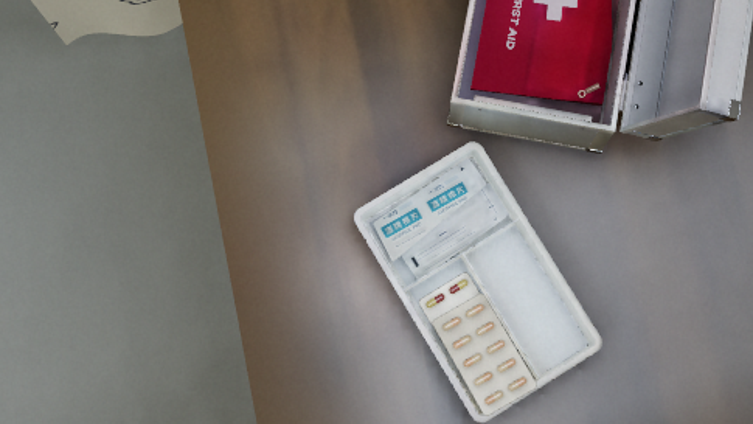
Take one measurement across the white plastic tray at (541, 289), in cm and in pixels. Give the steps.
Actual size ≈ 23.9 cm
Edges: (413, 175), (542, 386)
Size in pixels = sqrt((542 - 413)^2 + (386 - 175)^2) = 247 px
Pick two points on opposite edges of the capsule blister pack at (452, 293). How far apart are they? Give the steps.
Actual size ≈ 5.7 cm
Edges: (424, 313), (472, 281)
Size in pixels = sqrt((472 - 424)^2 + (313 - 281)^2) = 58 px
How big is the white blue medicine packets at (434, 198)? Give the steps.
Actual size ≈ 11.8 cm
Edges: (383, 242), (474, 166)
Size in pixels = sqrt((474 - 383)^2 + (242 - 166)^2) = 119 px
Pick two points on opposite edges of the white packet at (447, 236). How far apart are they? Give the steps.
Actual size ≈ 11.2 cm
Edges: (408, 266), (498, 198)
Size in pixels = sqrt((498 - 408)^2 + (266 - 198)^2) = 113 px
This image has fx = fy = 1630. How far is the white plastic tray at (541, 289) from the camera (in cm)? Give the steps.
Distance = focal length * actual size / size in pixels = 1630 * 23.9 / 247 = 157.7 cm
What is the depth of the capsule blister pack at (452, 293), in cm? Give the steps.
Distance = focal length * actual size / size in pixels = 1630 * 5.7 / 58 = 160.2 cm
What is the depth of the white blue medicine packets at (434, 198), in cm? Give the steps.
Distance = focal length * actual size / size in pixels = 1630 * 11.8 / 119 = 161.6 cm
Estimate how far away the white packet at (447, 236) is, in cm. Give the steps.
Distance = focal length * actual size / size in pixels = 1630 * 11.2 / 113 = 161.6 cm
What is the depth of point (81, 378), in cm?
229.5
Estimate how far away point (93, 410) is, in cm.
228.5
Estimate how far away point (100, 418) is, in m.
2.28
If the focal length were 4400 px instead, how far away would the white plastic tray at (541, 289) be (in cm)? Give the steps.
Distance = focal length * actual size / size in pixels = 4400 * 23.9 / 247 = 425.7 cm
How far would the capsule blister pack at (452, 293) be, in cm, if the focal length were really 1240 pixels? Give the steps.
Distance = focal length * actual size / size in pixels = 1240 * 5.7 / 58 = 121.9 cm
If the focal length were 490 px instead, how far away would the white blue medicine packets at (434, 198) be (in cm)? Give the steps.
Distance = focal length * actual size / size in pixels = 490 * 11.8 / 119 = 48.6 cm
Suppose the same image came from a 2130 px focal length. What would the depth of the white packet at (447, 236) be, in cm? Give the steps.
Distance = focal length * actual size / size in pixels = 2130 * 11.2 / 113 = 211.1 cm
